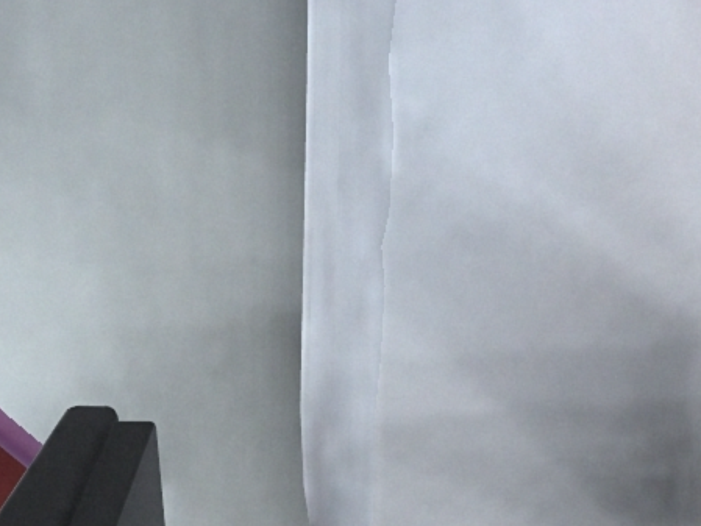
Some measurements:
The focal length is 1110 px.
**Question:** Determine the distance from pixel (239, 503) to pixel (476, 454). Measure in cm. Answer in JSON.
**Answer:** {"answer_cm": 4.4}

**Question:** What is the distance between the camera and pixel (381, 39) (cm)? Answer in JSON.
**Answer:** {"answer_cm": 7.8}

**Question:** Which object has the greater depth, pixel (78, 395) or pixel (583, 467)? Answer in JSON.
**Answer:** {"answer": "pixel (78, 395)"}

**Question:** Compute the depth of pixel (476, 454) in camera coordinates. Measure in cm. Answer in JSON.
**Answer:** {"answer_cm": 9.2}

**Question:** which of pixel (239, 503) and pixel (551, 150) does the camera see from farther away
Answer in JSON.
**Answer:** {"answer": "pixel (239, 503)"}

**Question:** How far off is pixel (645, 22) from whoever took this picture (cm)? Answer in JSON.
**Answer:** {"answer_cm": 8.0}

